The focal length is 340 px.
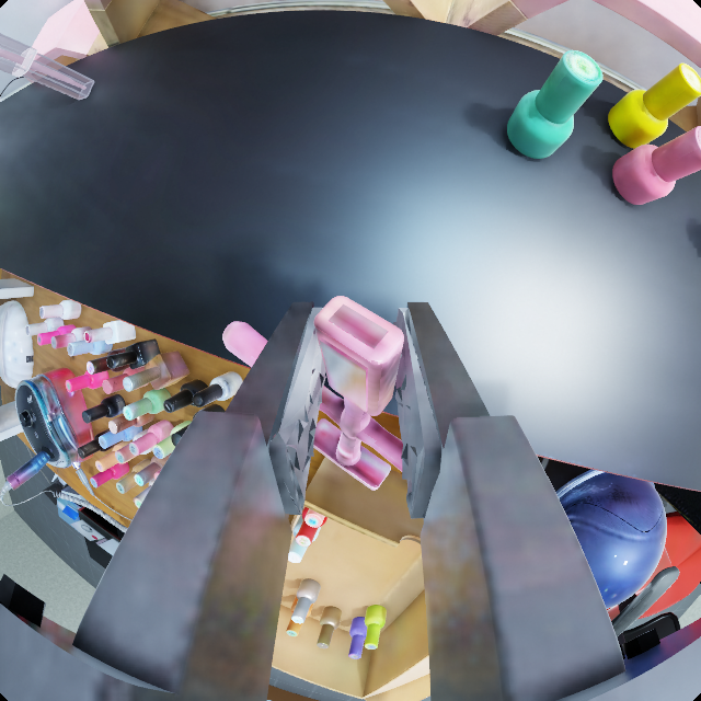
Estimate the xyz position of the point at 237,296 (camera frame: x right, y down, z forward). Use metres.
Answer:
(-0.068, -0.033, 0.194)

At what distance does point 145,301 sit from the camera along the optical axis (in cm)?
20.7

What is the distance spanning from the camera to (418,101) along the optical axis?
15.7 cm

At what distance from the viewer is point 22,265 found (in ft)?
0.765

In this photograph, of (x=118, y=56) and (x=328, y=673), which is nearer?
(x=118, y=56)

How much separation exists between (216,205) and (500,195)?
168 mm

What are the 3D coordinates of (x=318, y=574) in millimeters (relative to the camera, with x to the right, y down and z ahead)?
(-48, 330, 421)

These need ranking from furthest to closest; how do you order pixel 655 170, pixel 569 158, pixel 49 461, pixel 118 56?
pixel 49 461 > pixel 118 56 > pixel 569 158 > pixel 655 170

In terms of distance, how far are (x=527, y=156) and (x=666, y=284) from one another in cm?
12.3

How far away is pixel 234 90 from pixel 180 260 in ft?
0.408

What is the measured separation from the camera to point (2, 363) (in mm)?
435

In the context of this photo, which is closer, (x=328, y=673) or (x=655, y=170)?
(x=655, y=170)

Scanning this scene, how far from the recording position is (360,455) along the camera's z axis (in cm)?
13.0

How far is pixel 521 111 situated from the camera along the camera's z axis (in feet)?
0.403

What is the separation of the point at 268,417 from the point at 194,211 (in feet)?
0.660

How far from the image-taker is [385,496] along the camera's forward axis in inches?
12.50

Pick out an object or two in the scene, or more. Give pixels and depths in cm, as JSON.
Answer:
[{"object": "mint green nail polish bottle", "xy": [549, 135], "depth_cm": 12.1}]

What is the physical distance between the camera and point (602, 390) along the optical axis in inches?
6.50
